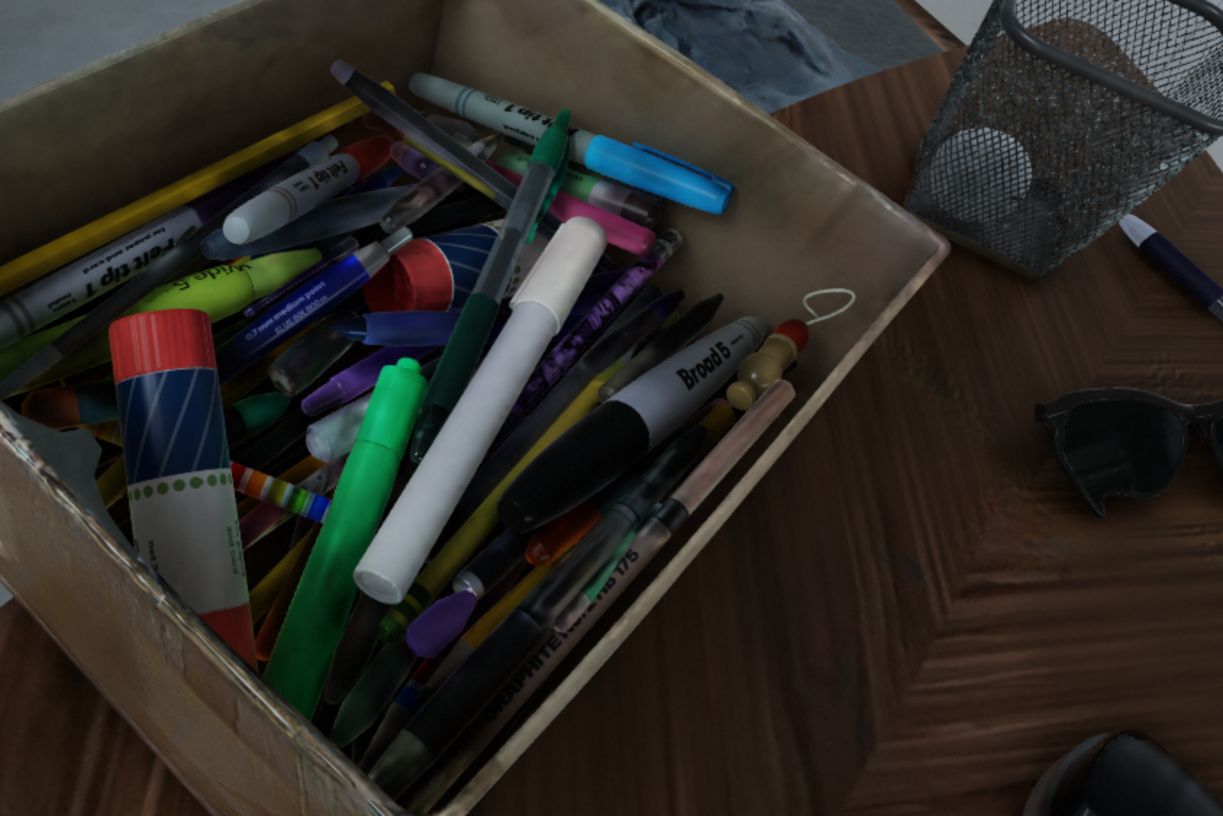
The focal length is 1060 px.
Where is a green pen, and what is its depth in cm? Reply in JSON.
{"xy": [465, 342], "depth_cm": 31.6}
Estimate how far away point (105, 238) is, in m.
0.304
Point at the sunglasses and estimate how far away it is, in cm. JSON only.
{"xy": [1107, 450], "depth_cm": 39.8}
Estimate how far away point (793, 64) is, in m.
1.304
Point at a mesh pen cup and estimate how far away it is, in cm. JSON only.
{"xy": [1003, 239], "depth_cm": 47.0}
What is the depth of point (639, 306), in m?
0.354
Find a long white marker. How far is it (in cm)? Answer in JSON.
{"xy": [383, 555], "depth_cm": 26.2}
